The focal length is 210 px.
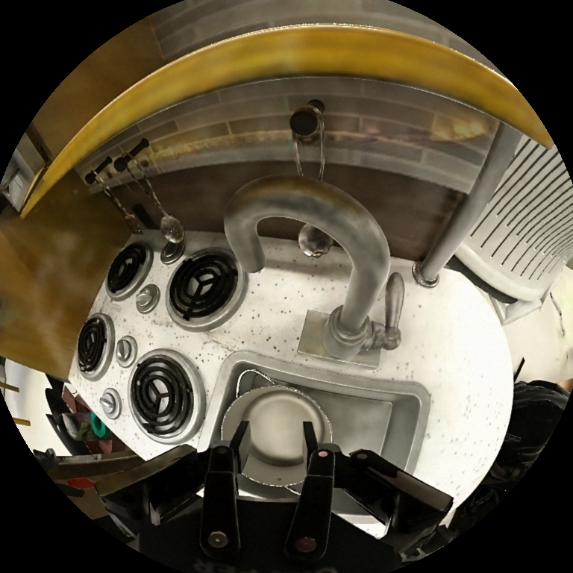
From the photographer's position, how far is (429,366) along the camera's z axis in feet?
0.648

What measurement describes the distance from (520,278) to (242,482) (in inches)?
27.53

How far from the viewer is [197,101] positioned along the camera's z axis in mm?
119

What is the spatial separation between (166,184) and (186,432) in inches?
13.32

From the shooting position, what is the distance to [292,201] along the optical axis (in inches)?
2.96

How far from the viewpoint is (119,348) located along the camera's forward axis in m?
0.236

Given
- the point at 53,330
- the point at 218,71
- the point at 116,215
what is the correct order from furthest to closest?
1. the point at 116,215
2. the point at 53,330
3. the point at 218,71

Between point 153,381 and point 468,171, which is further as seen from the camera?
point 153,381

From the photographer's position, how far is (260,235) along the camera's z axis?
0.318 metres

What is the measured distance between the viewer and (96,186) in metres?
0.240

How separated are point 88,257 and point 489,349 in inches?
27.91

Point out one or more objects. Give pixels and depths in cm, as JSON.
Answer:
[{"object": "faucet", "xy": [301, 204], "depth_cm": 7.5}]

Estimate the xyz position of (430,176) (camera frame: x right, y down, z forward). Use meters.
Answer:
(0.123, -0.093, 0.131)

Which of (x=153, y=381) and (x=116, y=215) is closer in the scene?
(x=153, y=381)

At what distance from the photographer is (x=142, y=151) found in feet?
0.569

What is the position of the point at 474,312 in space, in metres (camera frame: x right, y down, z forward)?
(0.269, 0.038, 0.214)

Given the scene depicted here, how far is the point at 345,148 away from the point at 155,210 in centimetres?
34.3

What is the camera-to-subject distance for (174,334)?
259 millimetres
